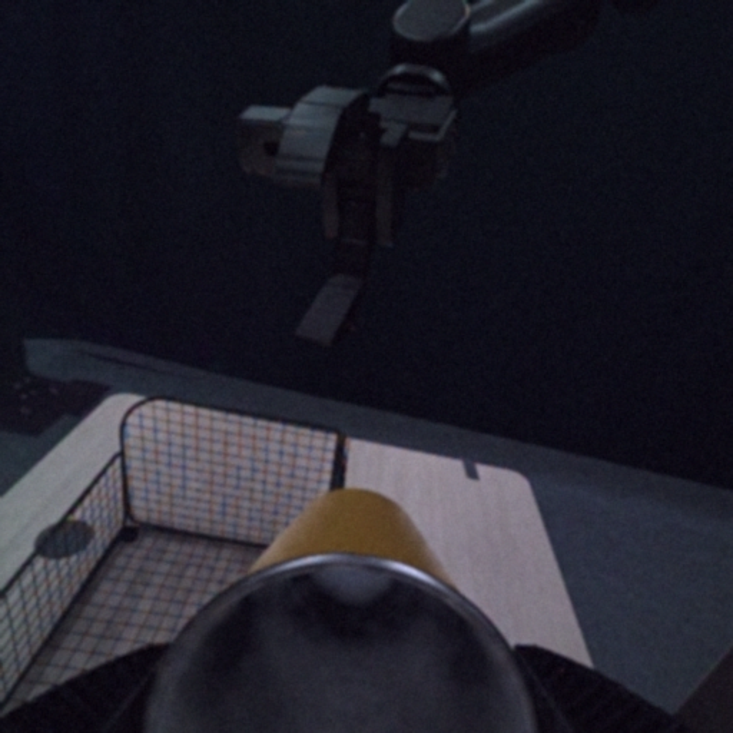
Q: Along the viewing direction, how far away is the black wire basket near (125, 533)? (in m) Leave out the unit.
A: 0.475
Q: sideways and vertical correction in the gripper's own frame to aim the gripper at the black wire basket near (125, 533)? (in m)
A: 0.231 to the left; 0.077 down
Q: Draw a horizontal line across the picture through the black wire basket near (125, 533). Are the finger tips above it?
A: no
